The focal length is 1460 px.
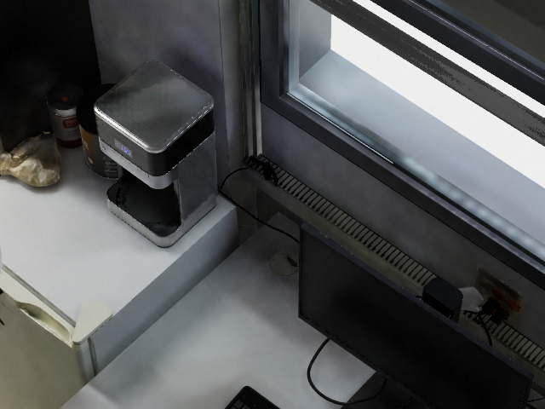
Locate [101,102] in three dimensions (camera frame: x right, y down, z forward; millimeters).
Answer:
(-366, -218, 3125)

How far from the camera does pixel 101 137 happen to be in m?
3.172

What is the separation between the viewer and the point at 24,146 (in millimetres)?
3442

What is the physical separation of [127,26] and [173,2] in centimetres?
25.0

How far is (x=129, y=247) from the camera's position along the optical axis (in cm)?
334.2

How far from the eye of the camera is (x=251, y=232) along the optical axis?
3746 millimetres

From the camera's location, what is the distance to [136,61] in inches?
134.84

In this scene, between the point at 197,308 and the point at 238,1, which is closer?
the point at 238,1

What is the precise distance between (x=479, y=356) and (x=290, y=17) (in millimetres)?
818

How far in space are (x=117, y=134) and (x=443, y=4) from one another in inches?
31.34

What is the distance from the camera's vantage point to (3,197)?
342.7 cm

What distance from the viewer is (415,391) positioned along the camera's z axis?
3026mm

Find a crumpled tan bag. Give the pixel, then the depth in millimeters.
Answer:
(39,168), 3412 millimeters

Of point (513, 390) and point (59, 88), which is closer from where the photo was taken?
point (513, 390)

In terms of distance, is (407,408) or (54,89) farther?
(54,89)

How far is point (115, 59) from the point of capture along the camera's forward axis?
349.4 cm

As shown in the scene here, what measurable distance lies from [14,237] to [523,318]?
1.167 metres

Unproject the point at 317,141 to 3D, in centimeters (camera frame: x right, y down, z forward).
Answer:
(10.0, -14.2, 327.3)
